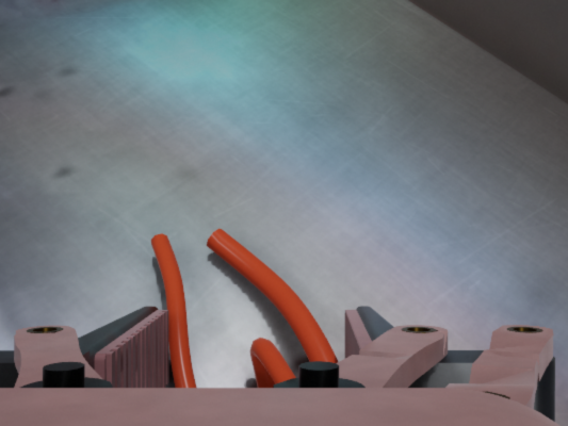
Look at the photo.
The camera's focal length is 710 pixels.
- Calculate the distance from the spot at [35, 402] to the spot at [189, 358].
a) 125 millimetres
b) 57 millimetres
- a
- What is the depth value of the spot at [58, 344]?
a) 111 millimetres
b) 228 millimetres
- a
- how about the spot at [362, 404], is it farther than 80 millimetres from the camera
a) Yes
b) No
- b
- What's the spatial distance between the spot at [362, 404] and the spot at [239, 250]?
a) 413 millimetres
b) 152 millimetres
c) 251 millimetres
- b
